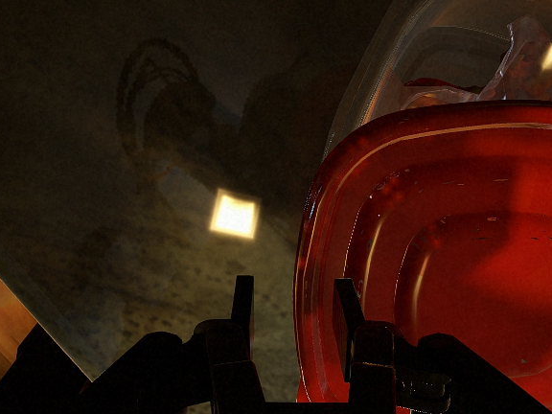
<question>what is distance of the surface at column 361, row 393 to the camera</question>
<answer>14.1 centimetres</answer>
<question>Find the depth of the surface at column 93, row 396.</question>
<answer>14.5 centimetres</answer>
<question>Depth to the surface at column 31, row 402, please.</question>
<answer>58.8 centimetres</answer>
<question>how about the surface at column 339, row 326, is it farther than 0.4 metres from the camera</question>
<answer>No</answer>
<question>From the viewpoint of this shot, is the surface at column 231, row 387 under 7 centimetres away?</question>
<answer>No</answer>
